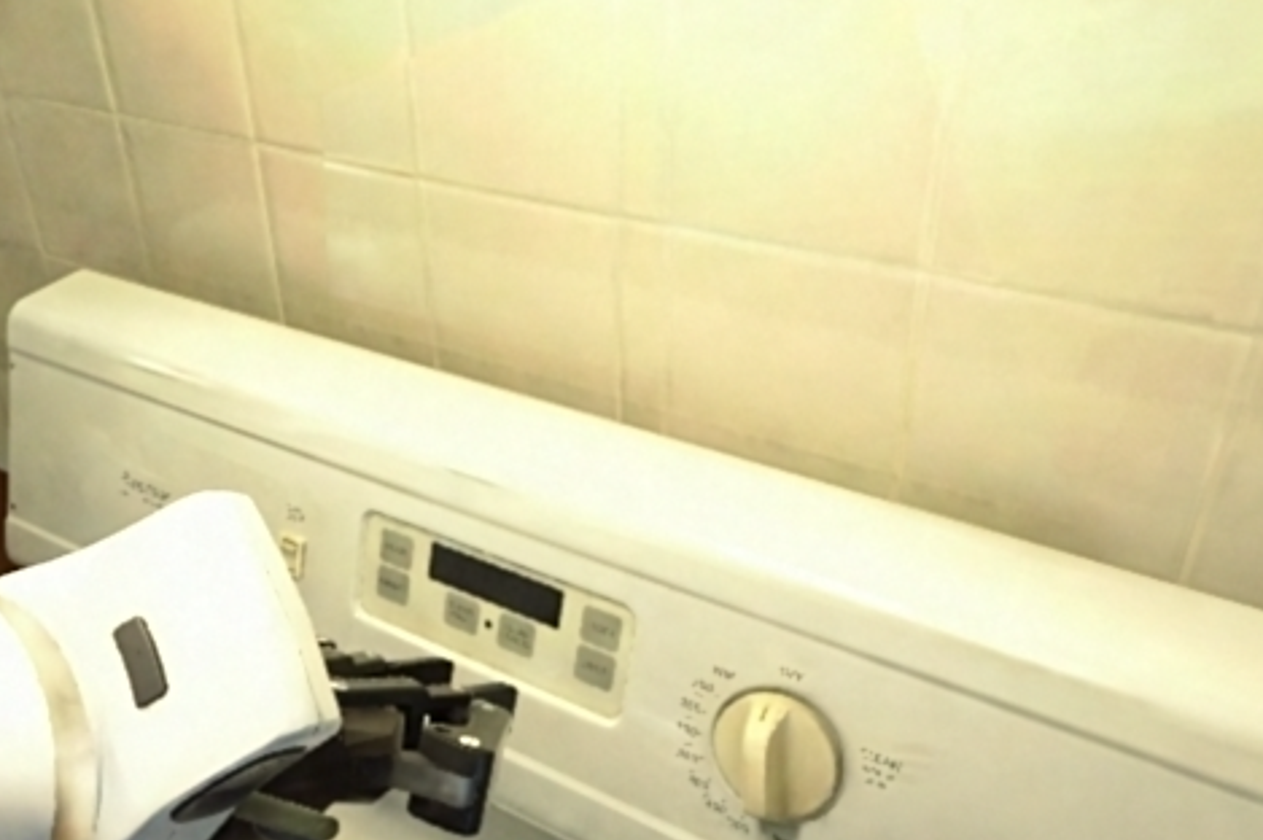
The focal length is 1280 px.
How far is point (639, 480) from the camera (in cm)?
53.0
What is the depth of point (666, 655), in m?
0.517
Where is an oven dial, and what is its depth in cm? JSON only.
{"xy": [760, 728], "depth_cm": 47.9}
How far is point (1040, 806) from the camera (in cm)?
44.0
